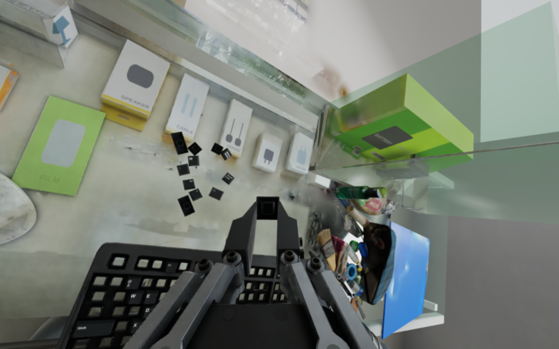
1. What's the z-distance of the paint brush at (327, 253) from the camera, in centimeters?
The camera sees the paint brush at (327, 253) at a depth of 52.1 centimeters.
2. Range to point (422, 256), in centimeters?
Point (422, 256) sits 81.2 centimeters from the camera.
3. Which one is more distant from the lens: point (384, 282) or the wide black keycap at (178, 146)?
In terms of distance to the camera, between point (384, 282) and the wide black keycap at (178, 146) the larger belongs to point (384, 282).
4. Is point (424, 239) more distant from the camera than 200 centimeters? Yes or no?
No.
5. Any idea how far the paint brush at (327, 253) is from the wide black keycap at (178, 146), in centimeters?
The vector from the paint brush at (327, 253) to the wide black keycap at (178, 146) has a length of 40.3 centimeters.
